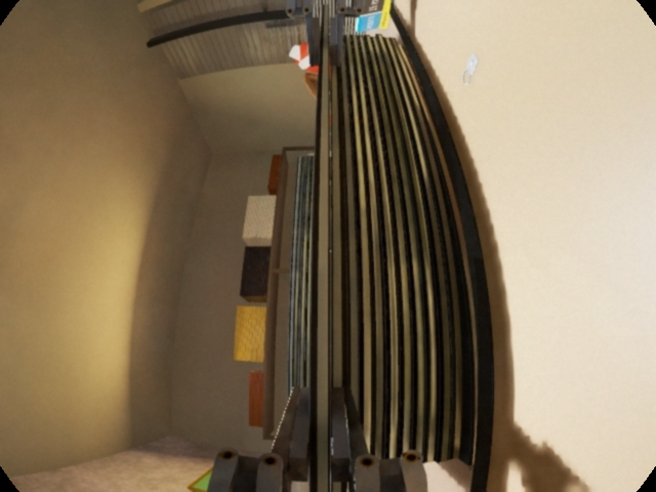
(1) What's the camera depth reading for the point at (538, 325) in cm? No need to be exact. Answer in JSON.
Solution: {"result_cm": 10}
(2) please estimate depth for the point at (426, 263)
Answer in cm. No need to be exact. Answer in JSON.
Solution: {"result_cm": 23}
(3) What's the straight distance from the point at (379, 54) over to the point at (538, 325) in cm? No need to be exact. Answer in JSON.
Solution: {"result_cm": 42}
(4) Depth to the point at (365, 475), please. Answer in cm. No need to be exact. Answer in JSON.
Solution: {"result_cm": 8}
